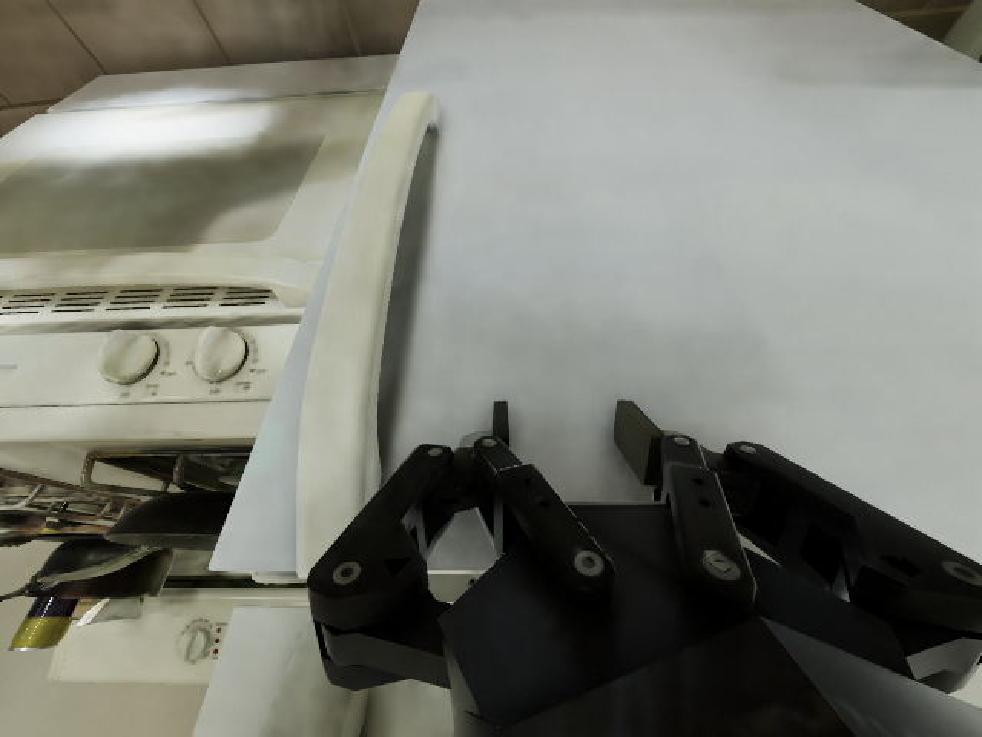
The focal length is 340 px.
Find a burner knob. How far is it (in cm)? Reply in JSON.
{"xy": [137, 355], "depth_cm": 32.9}
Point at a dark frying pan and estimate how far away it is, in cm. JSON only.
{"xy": [148, 521], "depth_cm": 30.9}
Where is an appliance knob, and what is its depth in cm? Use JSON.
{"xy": [191, 639], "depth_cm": 65.6}
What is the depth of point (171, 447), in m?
0.358
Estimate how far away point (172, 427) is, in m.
0.310
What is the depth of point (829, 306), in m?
0.213
